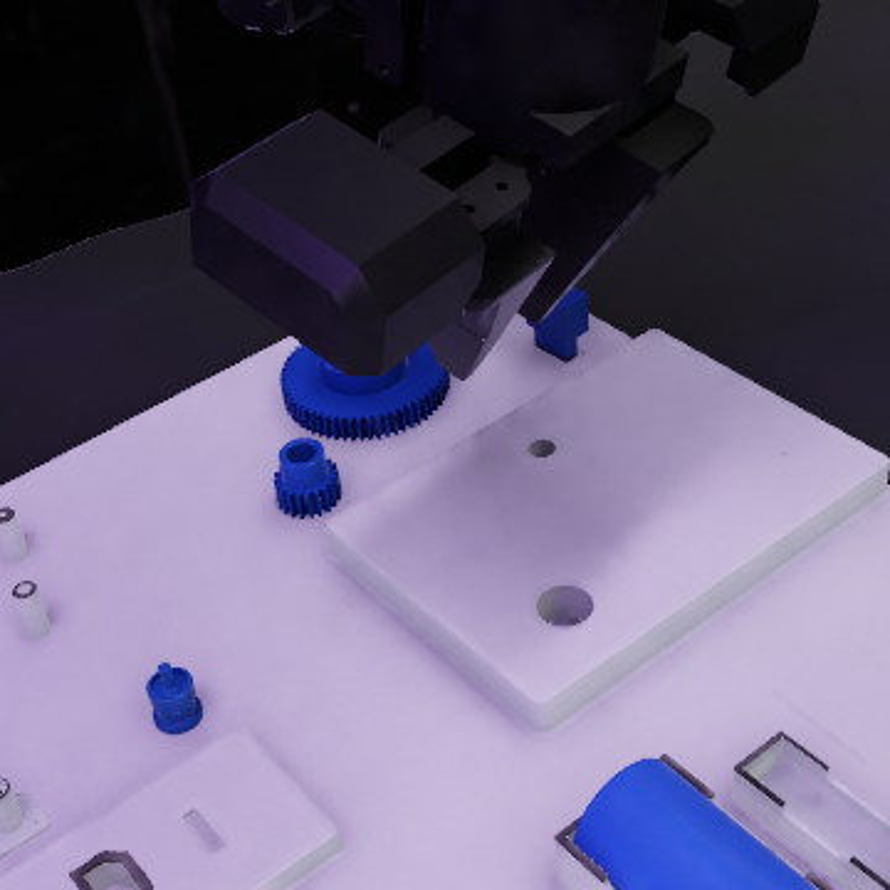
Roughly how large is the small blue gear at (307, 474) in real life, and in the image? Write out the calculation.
Real span ≈ 2.5 cm
Opposite edges: (307, 438), (307, 513)
Apparent span = 513 - 438 = 75 px
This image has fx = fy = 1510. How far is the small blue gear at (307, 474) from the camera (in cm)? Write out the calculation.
Depth = focal length * real span / apparent span = 1510 * 2.5 / 75 = 50.3 cm
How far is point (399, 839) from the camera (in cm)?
40.6
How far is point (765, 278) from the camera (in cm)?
59.9
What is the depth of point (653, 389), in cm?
52.0
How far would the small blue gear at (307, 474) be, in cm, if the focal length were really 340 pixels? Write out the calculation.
Depth = focal length * real span / apparent span = 340 * 2.5 / 75 = 11.3 cm
